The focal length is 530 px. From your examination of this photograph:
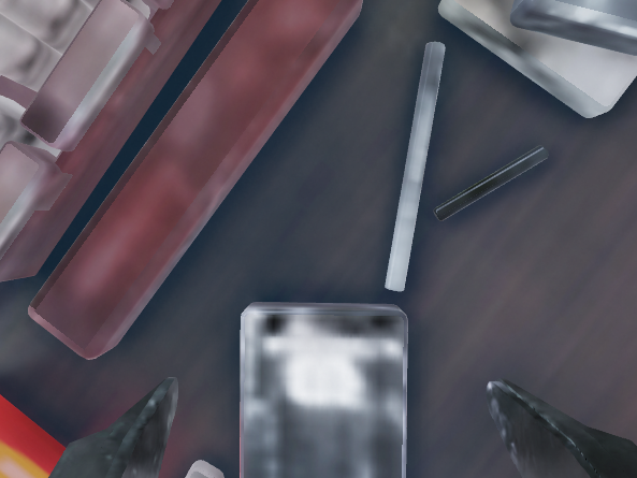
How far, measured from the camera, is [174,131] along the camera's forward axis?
0.16m

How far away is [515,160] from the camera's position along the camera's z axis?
0.604ft

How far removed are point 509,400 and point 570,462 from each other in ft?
0.08

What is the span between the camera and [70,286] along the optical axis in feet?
0.54

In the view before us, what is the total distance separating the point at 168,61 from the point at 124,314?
84mm

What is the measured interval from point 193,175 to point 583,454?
12.2cm

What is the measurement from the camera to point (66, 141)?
0.15m

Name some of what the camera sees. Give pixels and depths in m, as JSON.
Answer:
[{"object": "short black stick", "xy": [464, 198], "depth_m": 0.182}, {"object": "long dark red block", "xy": [145, 220], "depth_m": 0.163}, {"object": "thin whitish-gray stick", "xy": [413, 193], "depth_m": 0.181}, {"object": "reddish-brown tray", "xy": [42, 187], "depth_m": 0.152}]

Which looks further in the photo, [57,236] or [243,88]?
[57,236]

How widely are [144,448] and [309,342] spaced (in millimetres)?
77

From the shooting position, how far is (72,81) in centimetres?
14.5

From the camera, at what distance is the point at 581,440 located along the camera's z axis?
0.325 feet

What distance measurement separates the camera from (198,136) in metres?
0.16

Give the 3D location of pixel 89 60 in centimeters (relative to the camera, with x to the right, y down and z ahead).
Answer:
(-6.4, -5.0, 14.5)

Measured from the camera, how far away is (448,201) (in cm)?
18.4

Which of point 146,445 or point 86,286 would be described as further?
point 86,286

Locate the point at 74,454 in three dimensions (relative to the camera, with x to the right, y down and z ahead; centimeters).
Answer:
(-4.2, 3.8, 9.1)
